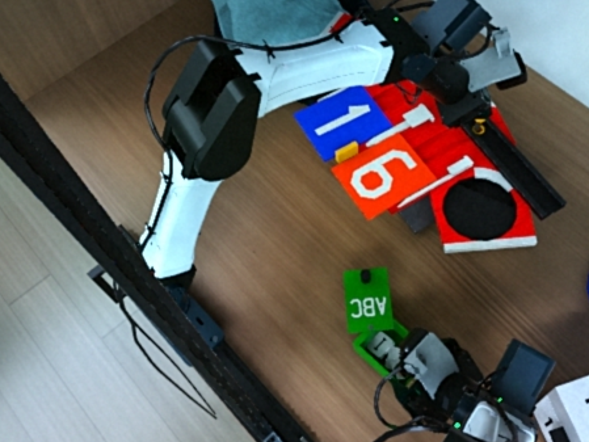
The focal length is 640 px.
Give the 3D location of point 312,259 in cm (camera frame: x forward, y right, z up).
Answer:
(104.5, 3.0, -6.2)

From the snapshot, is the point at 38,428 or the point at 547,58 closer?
the point at 547,58

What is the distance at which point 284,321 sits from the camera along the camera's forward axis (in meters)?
1.00

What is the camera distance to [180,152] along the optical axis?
0.73 meters

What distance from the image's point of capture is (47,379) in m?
1.78

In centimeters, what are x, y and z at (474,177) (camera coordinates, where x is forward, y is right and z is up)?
(95.6, 27.2, 6.5)

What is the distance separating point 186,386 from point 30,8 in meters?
1.02

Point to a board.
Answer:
[484,168]

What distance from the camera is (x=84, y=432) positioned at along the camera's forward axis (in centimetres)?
170.7

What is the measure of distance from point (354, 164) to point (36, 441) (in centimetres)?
124.7

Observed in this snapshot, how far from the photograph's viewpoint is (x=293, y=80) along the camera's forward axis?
0.68m

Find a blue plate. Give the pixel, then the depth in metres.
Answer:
(340,122), 1.017 metres

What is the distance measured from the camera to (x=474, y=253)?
3.342 ft

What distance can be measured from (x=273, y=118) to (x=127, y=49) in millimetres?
351

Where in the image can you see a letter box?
[370, 318]

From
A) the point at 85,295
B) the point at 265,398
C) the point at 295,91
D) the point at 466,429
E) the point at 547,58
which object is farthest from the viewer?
the point at 85,295

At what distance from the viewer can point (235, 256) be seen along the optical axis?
3.483 ft

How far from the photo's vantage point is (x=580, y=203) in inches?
40.93

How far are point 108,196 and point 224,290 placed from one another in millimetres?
285

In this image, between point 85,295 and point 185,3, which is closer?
point 185,3
